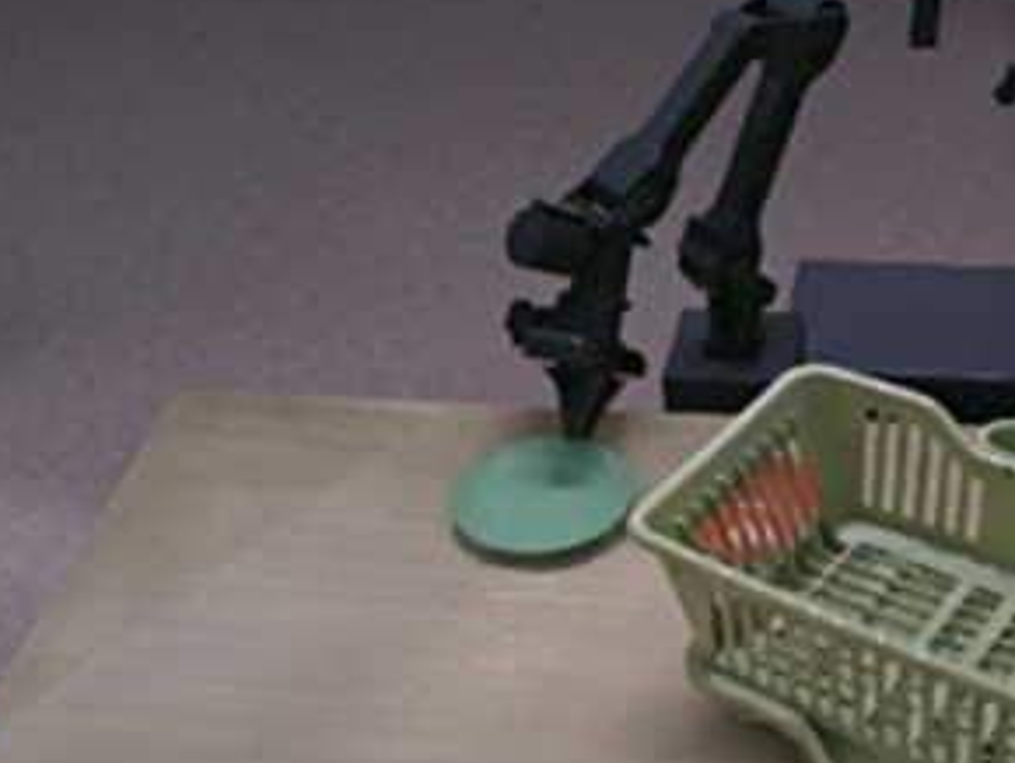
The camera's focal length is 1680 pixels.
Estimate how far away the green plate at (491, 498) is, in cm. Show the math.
Actual size: about 17.9 cm
Opposite edges: (448, 495), (632, 495)
Size in the image = 632 - 448 = 184 px
Depth = focal length * actual size / size in the image = 1680 * 17.9 / 184 = 163.4 cm
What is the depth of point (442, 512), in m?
1.636
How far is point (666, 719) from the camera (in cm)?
141.1
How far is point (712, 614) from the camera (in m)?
1.381
